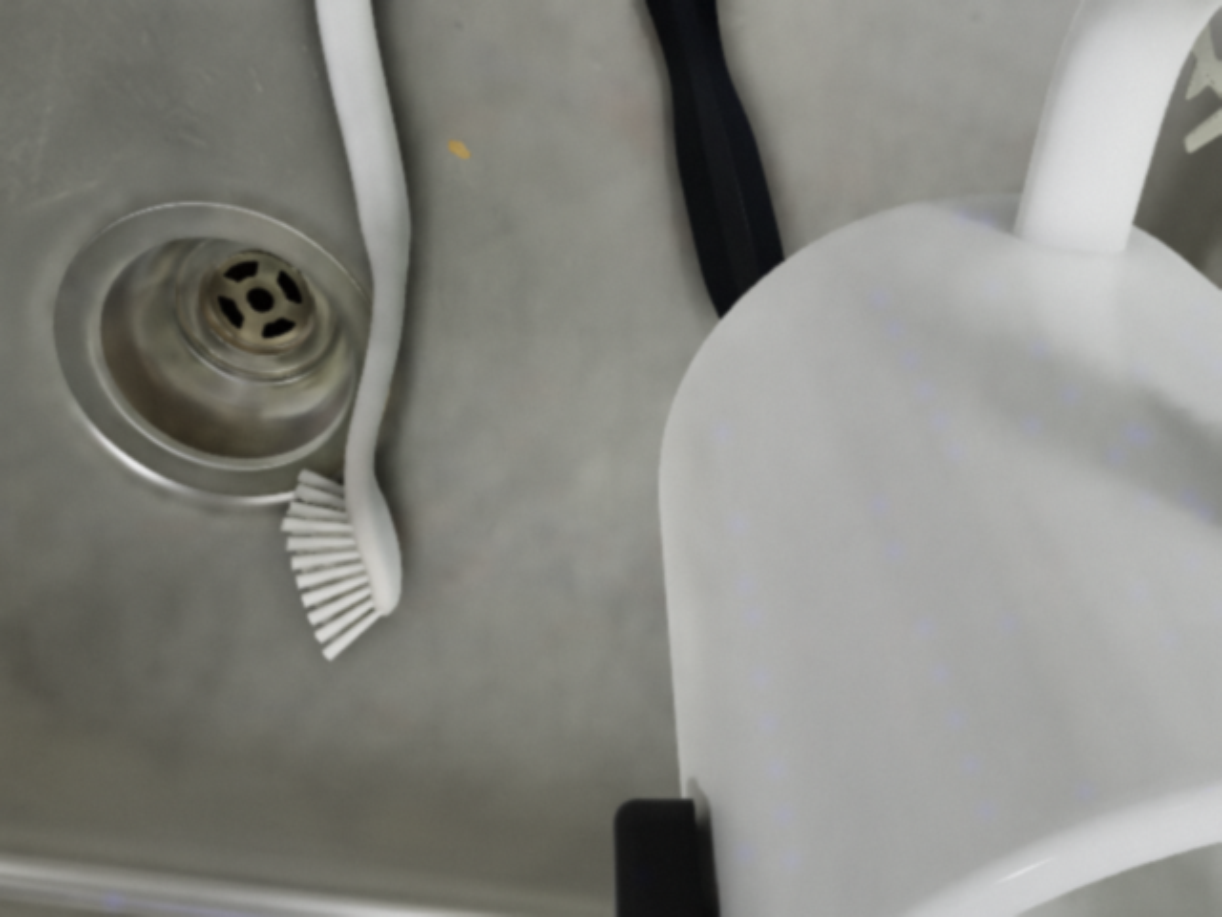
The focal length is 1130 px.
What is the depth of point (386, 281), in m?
0.348
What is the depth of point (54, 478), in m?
0.404
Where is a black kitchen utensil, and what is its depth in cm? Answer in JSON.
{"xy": [711, 188], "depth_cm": 33.6}
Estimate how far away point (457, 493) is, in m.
0.411
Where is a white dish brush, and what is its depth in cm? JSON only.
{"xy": [348, 539], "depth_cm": 39.0}
